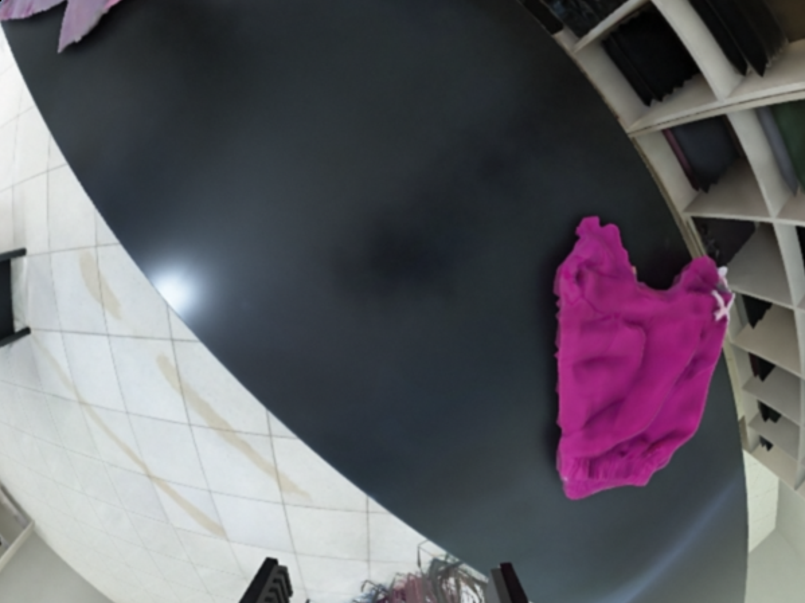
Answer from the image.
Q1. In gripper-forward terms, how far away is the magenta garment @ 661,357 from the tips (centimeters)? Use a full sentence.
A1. The gripper's remaining advance to be level with the magenta garment @ 661,357 is 14 centimeters.

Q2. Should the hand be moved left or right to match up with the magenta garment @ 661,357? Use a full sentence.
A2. Aligning the TCP with the magenta garment @ 661,357 requires a shift to the right.

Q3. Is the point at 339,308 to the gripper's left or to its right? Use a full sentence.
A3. Relative to the gripper, the point at 339,308 is on the left.

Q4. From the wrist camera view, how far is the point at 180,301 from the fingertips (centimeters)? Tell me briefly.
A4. The point at 180,301 lies roughly 23 centimeters from the fingertips.

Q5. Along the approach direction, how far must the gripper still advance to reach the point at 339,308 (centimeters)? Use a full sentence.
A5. The fingertips would draw even with the point at 339,308 after a forward move of 15 centimeters.

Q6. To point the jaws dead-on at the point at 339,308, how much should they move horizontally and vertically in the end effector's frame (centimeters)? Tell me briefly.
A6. It's 4 centimeters to the left and 8 centimeters up.

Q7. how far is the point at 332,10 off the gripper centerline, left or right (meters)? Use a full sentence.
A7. The lateral offset of the point at 332,10 from the gripper fingertips is 0.04 meters to the left.

